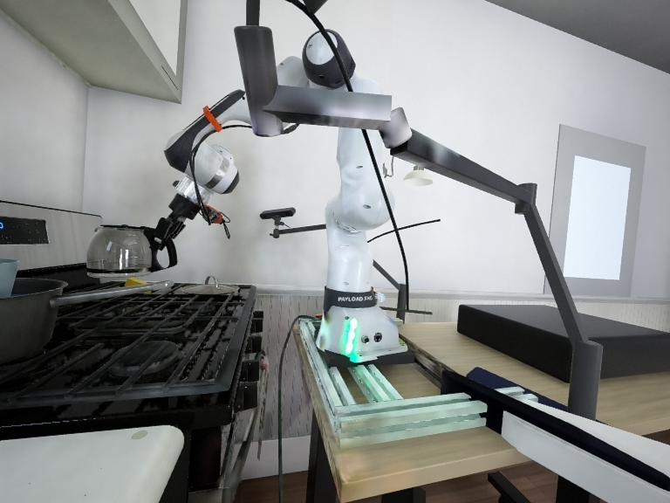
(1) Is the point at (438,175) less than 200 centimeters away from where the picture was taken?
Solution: yep
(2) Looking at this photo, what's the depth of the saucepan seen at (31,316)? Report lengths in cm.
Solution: 35.5 centimeters
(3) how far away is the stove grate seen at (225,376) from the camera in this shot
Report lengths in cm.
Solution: 35.7 centimeters
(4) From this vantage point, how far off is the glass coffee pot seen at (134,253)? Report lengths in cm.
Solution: 65.7 centimeters
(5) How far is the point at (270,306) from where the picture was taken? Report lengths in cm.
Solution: 115.6 centimeters
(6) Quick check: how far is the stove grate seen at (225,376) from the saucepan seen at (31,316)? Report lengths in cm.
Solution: 29.7 centimeters
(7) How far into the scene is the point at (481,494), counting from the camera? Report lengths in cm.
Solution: 116.9 centimeters
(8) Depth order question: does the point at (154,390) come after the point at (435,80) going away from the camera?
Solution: nope
